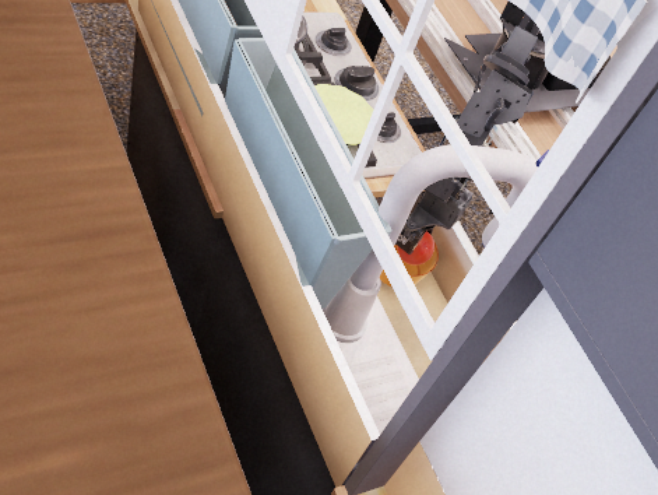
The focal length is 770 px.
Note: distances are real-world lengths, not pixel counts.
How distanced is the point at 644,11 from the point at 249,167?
1.560 feet

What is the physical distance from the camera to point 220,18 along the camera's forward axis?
77.2 centimetres

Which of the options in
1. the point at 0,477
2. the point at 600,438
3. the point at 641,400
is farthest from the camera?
the point at 0,477

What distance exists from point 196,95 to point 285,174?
216mm

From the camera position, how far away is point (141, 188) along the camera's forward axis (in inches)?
45.27

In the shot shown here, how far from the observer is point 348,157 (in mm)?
685

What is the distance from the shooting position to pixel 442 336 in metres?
0.489

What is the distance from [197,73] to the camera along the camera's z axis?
830 mm

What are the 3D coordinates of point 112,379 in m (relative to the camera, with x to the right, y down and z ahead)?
(-0.142, 0.088, 0.518)

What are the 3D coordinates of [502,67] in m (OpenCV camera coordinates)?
(0.171, -0.176, 0.762)

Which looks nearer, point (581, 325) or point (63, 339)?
point (581, 325)

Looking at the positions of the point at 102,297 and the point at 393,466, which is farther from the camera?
the point at 393,466

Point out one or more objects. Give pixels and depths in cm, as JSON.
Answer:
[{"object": "faucet", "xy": [411, 181], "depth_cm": 61.3}]

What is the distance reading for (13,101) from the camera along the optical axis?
0.649 m

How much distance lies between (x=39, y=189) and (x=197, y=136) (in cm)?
28.7

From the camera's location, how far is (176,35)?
873mm

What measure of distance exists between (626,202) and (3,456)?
1.251 ft

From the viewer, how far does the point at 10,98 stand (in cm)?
65.1
